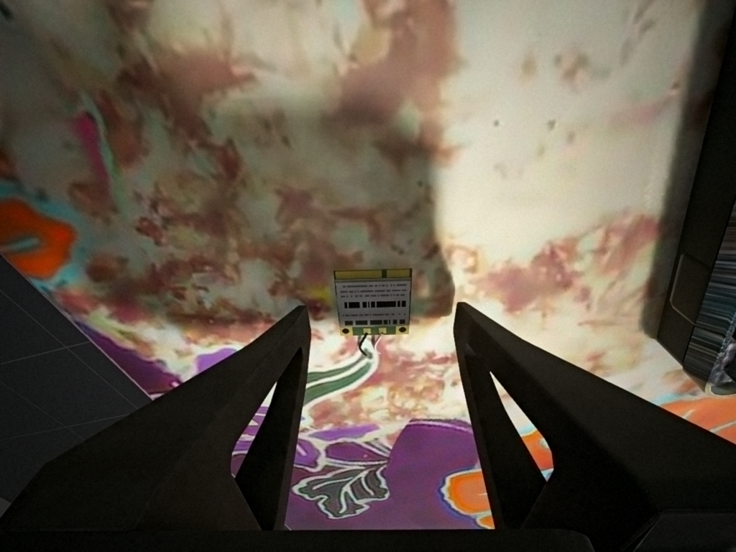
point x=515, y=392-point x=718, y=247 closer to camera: point x=515, y=392
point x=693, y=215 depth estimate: 9.7 cm
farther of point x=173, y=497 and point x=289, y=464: point x=289, y=464
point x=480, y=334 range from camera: 8.8 cm
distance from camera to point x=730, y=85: 7.8 cm
